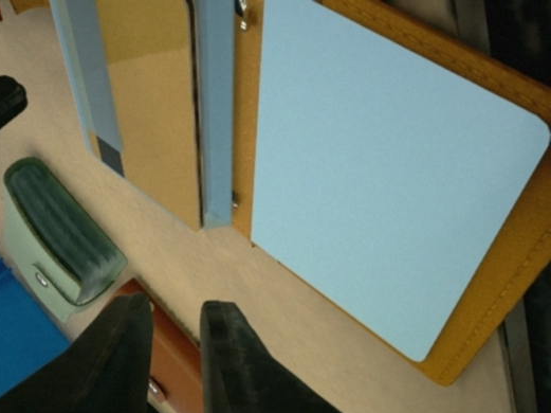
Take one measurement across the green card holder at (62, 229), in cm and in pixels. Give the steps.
Actual span ≈ 8.3 cm
Opposite edges: (3, 186), (100, 298)
Span in pixels = √((100 - 3)² + (298 - 186)²) = 148 px
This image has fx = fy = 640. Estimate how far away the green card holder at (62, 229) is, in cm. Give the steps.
Distance = focal length · actual span / span in pixels = 640 · 8.3 / 148 = 35.9 cm
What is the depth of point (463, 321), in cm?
16.3
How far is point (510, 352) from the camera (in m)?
0.165
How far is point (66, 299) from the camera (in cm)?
36.1
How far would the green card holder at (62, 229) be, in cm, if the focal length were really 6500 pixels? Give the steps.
Distance = focal length · actual span / span in pixels = 6500 · 8.3 / 148 = 364.5 cm
